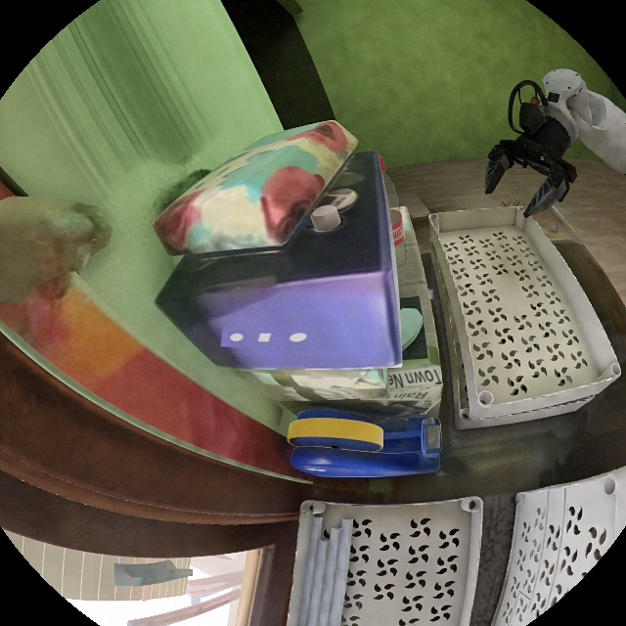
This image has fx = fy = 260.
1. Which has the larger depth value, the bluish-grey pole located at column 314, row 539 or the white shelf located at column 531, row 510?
The more distant is the bluish-grey pole.
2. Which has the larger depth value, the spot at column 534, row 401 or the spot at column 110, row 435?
The more distant is the spot at column 534, row 401.
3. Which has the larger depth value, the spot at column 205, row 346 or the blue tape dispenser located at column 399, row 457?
The more distant is the blue tape dispenser located at column 399, row 457.
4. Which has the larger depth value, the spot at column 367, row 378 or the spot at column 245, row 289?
The more distant is the spot at column 367, row 378.
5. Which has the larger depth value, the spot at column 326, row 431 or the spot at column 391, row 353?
The more distant is the spot at column 326, row 431.
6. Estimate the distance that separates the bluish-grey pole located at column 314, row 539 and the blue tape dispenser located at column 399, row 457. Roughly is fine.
Approximately 15 centimeters.
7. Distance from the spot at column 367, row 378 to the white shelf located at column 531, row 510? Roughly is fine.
Best guess: 26 centimeters.
